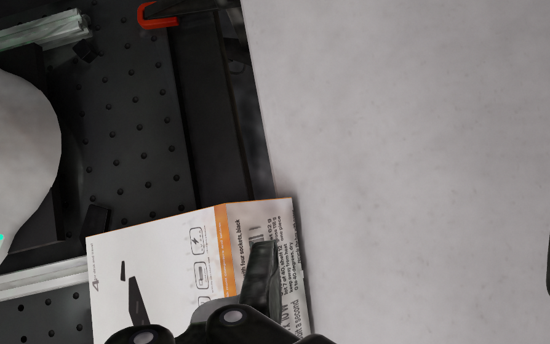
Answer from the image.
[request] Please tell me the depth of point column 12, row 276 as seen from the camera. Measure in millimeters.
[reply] 425
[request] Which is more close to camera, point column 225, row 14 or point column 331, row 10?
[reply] point column 331, row 10
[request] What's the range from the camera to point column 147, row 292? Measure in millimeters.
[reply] 317
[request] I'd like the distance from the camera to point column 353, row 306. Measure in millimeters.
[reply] 271
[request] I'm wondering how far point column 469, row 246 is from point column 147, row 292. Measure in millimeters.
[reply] 190
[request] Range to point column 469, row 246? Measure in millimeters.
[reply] 262
